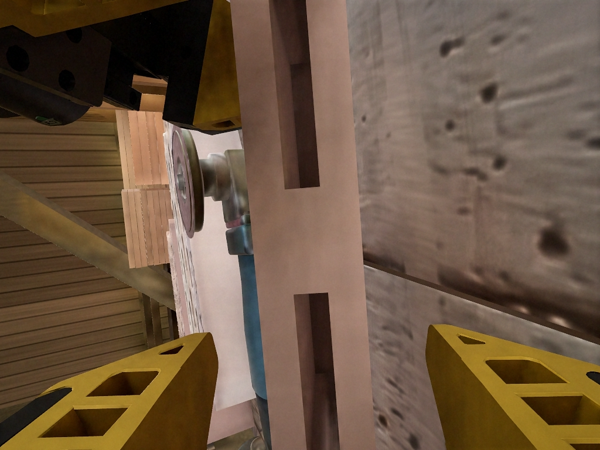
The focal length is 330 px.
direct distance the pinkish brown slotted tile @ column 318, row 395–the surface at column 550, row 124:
117 millimetres
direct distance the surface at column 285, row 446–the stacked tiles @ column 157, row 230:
1440 millimetres
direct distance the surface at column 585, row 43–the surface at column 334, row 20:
87 millimetres
